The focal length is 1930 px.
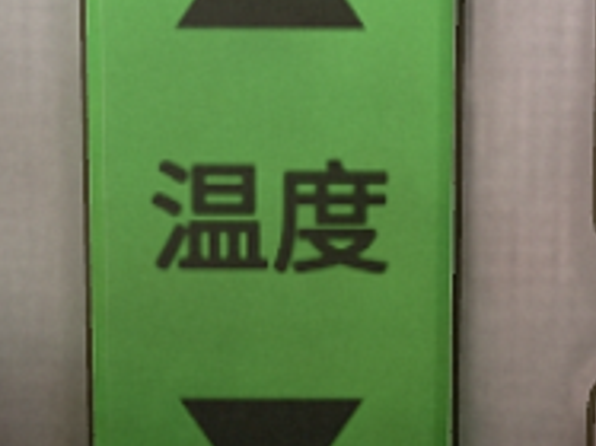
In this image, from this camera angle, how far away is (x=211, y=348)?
2.23 inches

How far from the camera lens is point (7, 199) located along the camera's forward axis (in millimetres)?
57

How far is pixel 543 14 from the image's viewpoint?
2.20 inches

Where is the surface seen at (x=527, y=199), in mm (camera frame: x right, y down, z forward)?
(7, -1, 57)

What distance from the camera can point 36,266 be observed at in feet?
0.19

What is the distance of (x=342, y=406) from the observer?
57 mm

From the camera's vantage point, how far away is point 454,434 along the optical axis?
5.8 centimetres

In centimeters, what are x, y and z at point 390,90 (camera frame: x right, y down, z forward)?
(0.3, -0.4, 5.5)

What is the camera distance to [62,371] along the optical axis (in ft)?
0.19

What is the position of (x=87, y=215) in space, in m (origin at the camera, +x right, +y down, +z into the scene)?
(-0.006, 0.000, 0.057)

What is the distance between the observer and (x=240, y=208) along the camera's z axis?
0.06 meters

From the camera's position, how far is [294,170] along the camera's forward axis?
56 millimetres
